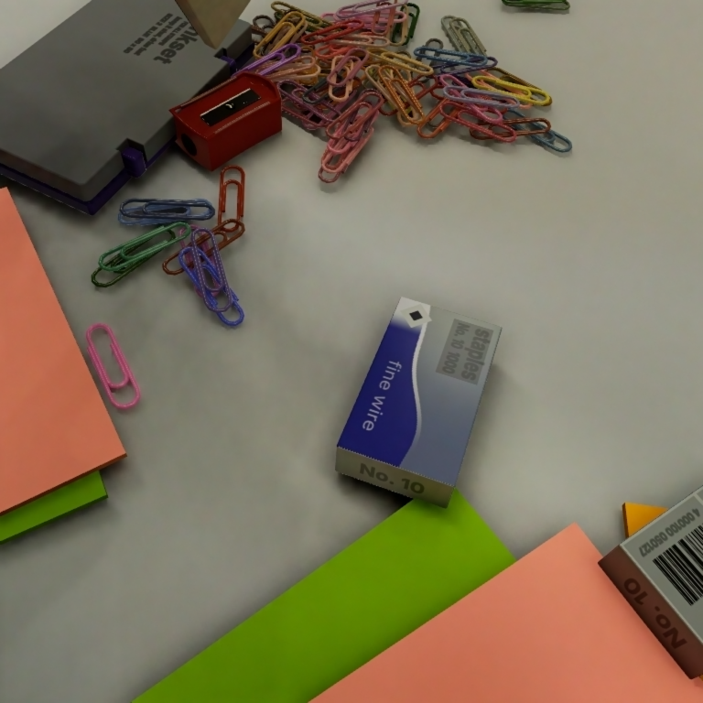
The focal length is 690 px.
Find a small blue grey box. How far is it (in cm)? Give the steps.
Position in the image: (425, 399)
Edges: (363, 384), (475, 418)
Size in the image = √((475 − 363)² + (418 − 384)²) = 117 px
Actual size ≈ 2.9 cm
Distance = focal length × actual size / size in the image = 690 × 2.9 / 117 = 17.1 cm
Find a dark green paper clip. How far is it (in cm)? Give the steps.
Position in the image: (135, 256)
Edges: (99, 266), (188, 224)
Size in the image = √((188 − 99)² + (266 − 224)²) = 98 px
Actual size ≈ 2.9 cm
Distance = focal length × actual size / size in the image = 690 × 2.9 / 98 = 20.4 cm
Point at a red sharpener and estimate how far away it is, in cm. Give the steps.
Position in the image: (251, 111)
Edges: (179, 146), (280, 93)
Size in the image = √((280 − 179)² + (146 − 93)²) = 114 px
Actual size ≈ 3.8 cm
Distance = focal length × actual size / size in the image = 690 × 3.8 / 114 = 23.0 cm
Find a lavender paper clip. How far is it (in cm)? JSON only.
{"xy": [484, 92], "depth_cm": 24.8}
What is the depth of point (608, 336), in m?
0.205
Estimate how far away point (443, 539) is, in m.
0.163
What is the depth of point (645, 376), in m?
0.198
